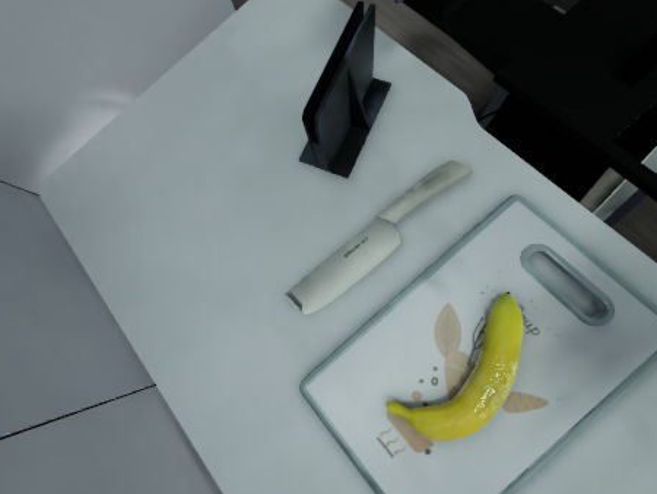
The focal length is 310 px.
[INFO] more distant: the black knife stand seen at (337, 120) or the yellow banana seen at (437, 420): black knife stand
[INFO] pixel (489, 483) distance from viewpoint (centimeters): 34
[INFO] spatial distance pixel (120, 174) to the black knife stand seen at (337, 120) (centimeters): 37
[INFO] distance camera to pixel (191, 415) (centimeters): 39
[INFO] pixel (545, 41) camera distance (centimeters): 45
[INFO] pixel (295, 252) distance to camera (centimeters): 42
